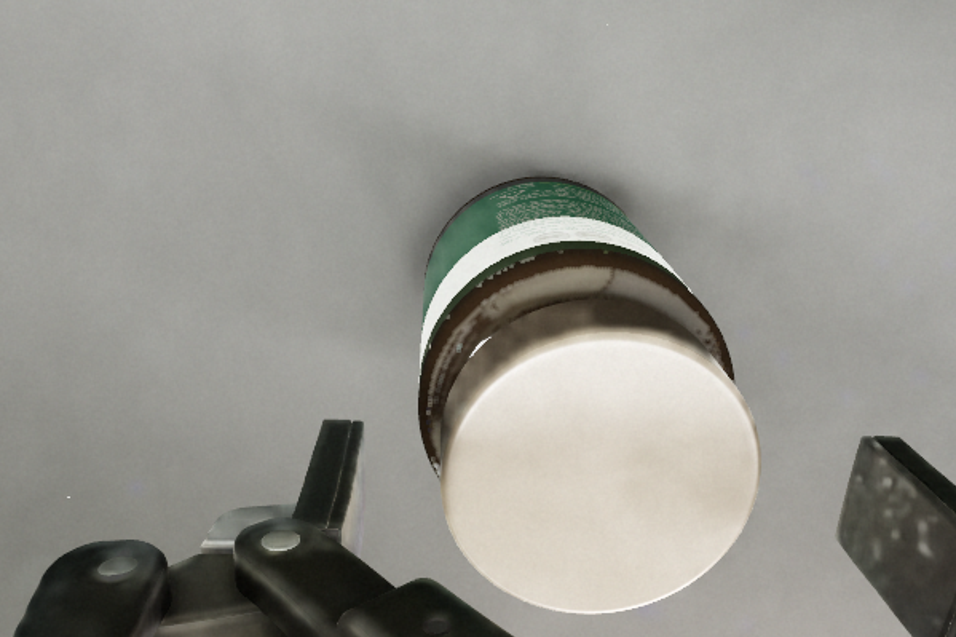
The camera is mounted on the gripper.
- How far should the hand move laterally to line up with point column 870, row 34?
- 8.2 centimeters right
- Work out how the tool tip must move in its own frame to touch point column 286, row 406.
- 7.6 centimeters left; 3.4 centimeters down; 9.7 centimeters forward
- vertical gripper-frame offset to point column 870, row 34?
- 6.9 centimeters up
